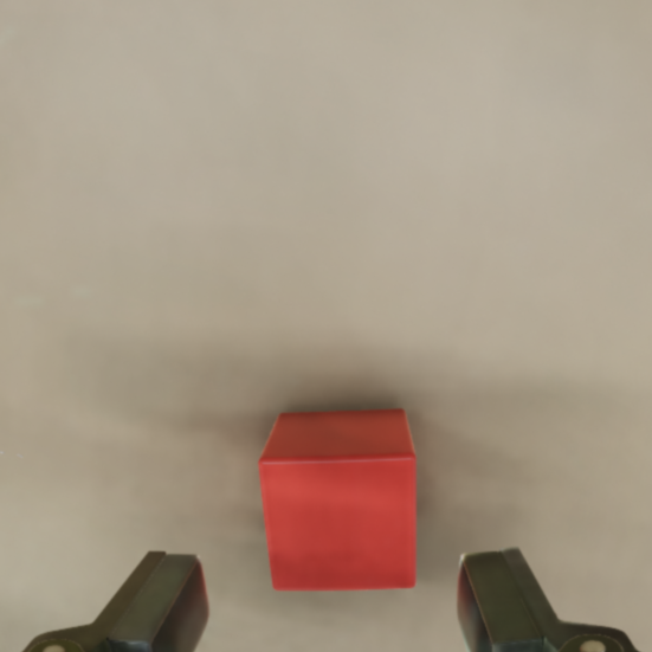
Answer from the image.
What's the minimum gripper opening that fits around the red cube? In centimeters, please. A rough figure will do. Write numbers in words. Five centimetres
